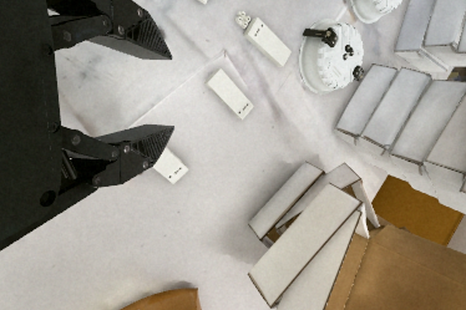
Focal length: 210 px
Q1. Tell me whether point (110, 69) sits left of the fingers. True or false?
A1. true

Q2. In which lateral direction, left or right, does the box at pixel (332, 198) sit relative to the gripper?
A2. right

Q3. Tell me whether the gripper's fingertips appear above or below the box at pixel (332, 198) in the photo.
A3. above

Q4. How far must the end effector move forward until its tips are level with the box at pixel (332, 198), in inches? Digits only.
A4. 6.2

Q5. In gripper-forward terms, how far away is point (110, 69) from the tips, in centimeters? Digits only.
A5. 9.9

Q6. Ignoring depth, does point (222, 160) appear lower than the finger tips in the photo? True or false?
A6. true

